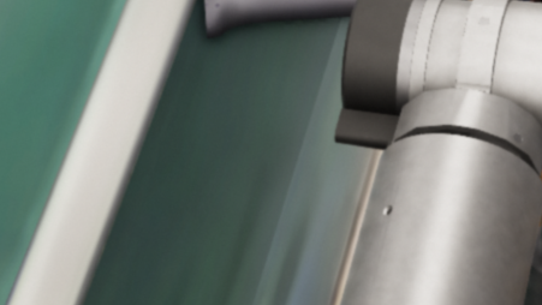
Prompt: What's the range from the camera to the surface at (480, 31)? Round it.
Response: approximately 0.7 meters

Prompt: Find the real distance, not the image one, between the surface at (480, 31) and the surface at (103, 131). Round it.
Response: approximately 0.6 meters

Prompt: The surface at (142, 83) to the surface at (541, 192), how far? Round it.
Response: approximately 0.7 meters

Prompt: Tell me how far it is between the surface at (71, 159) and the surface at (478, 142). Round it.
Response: approximately 0.7 meters

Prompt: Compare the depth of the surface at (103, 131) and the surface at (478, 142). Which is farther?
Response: the surface at (103, 131)

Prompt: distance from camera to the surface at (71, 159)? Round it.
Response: approximately 1.3 meters

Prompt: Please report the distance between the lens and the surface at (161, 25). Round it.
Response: approximately 1.4 meters

